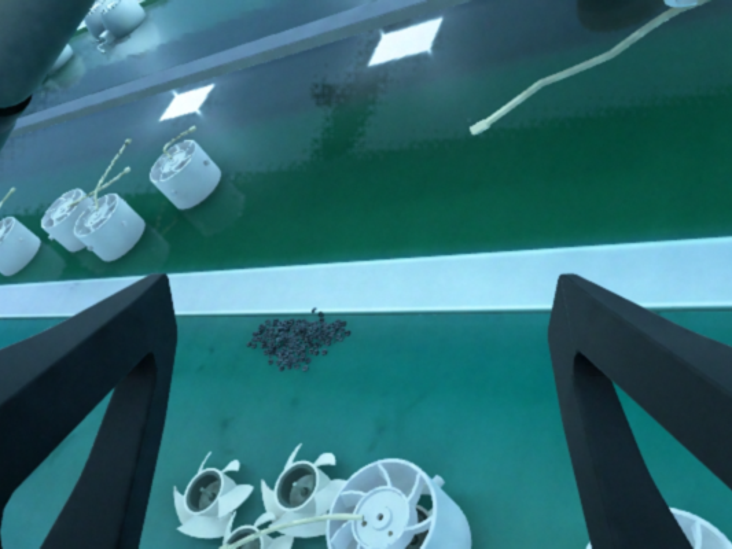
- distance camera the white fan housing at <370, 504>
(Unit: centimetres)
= 29.3
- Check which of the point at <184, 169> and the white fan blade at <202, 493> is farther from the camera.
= point at <184, 169>
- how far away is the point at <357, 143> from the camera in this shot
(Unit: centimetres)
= 54.3
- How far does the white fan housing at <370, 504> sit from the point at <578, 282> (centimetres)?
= 20.1
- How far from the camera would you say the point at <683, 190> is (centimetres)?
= 36.4
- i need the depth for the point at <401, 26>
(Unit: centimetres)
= 62.6
